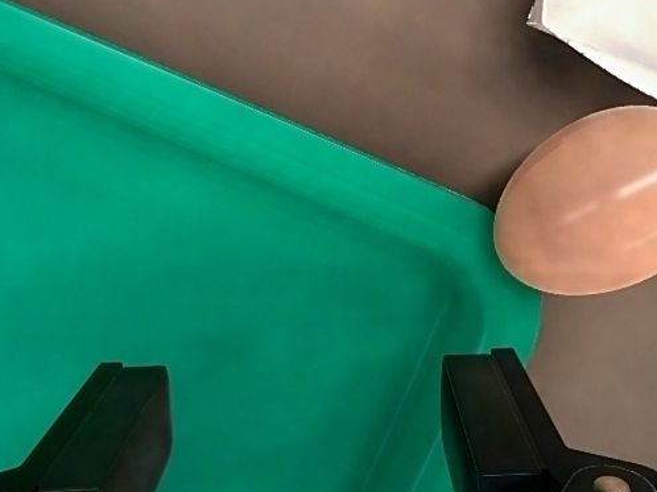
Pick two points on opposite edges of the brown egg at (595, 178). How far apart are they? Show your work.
Real size ≈ 4.1 cm
Endpoints: (568, 124), (646, 279)
Size in the image = √((646 - 568)² + (279 - 124)²) = 174 px
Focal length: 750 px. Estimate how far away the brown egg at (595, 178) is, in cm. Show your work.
Distance = focal length × real size / size in the image = 750 × 4.1 / 174 = 17.7 cm
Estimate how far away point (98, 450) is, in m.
0.126
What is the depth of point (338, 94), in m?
0.226
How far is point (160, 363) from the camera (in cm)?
23.1
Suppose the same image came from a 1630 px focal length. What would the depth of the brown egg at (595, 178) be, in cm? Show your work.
Distance = focal length × real size / size in the image = 1630 × 4.1 / 174 = 38.4 cm
